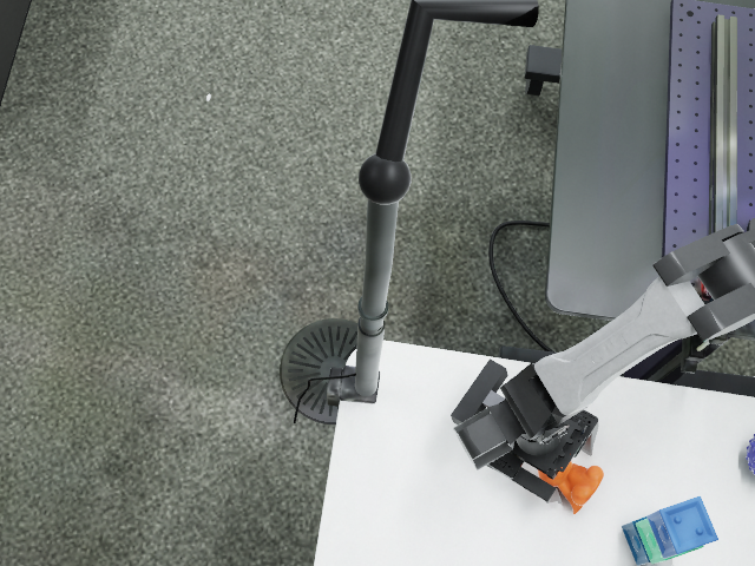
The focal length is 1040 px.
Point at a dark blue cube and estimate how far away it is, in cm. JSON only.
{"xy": [635, 550], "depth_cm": 134.6}
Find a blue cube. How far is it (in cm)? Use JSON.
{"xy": [682, 521], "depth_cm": 121.7}
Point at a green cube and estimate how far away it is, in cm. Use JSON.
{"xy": [647, 540], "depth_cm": 129.2}
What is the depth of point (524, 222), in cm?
218.9
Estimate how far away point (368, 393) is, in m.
1.385
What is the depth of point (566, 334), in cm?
212.1
